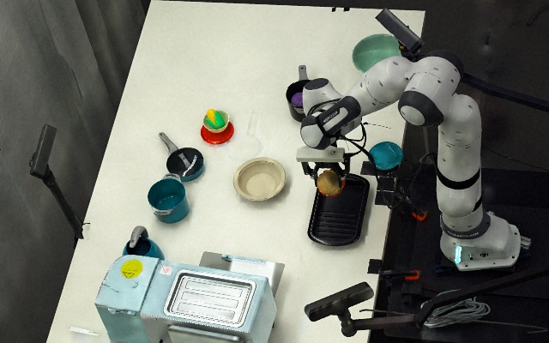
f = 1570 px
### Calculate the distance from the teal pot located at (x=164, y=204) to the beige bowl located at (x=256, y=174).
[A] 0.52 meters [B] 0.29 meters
[B]

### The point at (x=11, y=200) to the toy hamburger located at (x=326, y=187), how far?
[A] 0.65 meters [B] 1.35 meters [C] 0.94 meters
[C]

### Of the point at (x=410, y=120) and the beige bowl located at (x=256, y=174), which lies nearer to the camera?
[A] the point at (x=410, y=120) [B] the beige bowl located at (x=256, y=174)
[A]

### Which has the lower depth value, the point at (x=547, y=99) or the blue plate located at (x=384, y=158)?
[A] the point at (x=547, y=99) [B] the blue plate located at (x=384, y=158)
[B]

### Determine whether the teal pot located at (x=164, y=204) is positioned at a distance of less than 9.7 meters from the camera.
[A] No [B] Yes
[B]

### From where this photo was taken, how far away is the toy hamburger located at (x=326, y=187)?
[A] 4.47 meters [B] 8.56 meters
[A]

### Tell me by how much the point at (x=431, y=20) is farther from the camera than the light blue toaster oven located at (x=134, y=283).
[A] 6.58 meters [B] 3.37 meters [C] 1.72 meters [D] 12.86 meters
[C]

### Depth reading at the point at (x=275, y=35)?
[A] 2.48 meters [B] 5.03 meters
[B]

